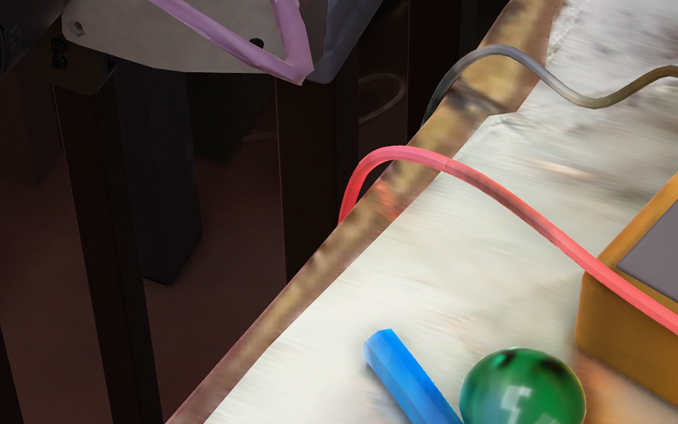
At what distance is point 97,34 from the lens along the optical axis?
554mm

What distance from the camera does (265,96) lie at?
1.572 m

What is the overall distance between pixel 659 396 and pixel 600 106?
0.251 feet

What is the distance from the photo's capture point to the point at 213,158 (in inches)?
60.33

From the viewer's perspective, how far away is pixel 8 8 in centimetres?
51.2

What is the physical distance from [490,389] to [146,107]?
93.3cm

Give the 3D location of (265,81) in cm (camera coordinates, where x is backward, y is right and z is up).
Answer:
(-155.9, -6.2, 11.1)

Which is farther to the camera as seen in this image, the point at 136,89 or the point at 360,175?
the point at 136,89

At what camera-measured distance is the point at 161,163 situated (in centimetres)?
136.2

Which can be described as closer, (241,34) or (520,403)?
(520,403)

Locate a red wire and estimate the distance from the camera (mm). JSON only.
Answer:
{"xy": [467, 171], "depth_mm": 420}

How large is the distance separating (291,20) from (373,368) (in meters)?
0.112

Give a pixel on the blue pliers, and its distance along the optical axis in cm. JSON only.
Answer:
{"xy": [405, 381], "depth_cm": 40.7}

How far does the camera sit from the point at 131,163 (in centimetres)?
136.2

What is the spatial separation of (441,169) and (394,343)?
4.3 cm

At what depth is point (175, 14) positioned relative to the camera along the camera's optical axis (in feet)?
1.487

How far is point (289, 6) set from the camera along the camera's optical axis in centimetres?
48.9

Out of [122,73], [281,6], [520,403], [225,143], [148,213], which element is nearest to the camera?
[520,403]

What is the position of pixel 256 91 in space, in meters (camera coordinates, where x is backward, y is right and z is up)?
(-1.547, -0.069, 0.101)
